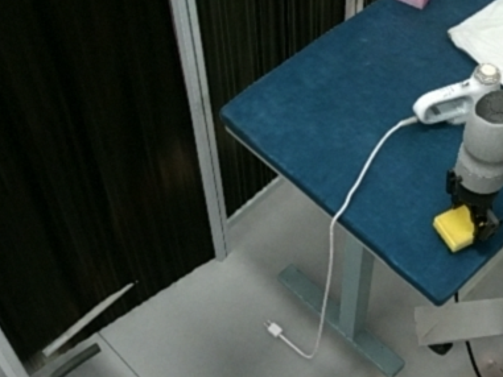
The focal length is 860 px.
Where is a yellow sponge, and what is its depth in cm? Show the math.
Location: (449, 223)
Opposite edges: (447, 210), (465, 246)
Size in pixels = sqrt((465 - 447)^2 + (246 - 210)^2) = 40 px
Real size ≈ 7.2 cm
Distance from the camera = focal length * real size / size in pixels = 860 * 7.2 / 40 = 154.8 cm
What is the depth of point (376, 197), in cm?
162.4
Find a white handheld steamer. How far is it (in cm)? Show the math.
Location: (441, 103)
Opposite edges: (422, 121), (501, 78)
Size in pixels = sqrt((501 - 422)^2 + (121 - 78)^2) = 90 px
Real size ≈ 18.0 cm
Distance from the camera = focal length * real size / size in pixels = 860 * 18.0 / 90 = 172.0 cm
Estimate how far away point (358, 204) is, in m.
1.610
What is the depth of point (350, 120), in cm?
173.9
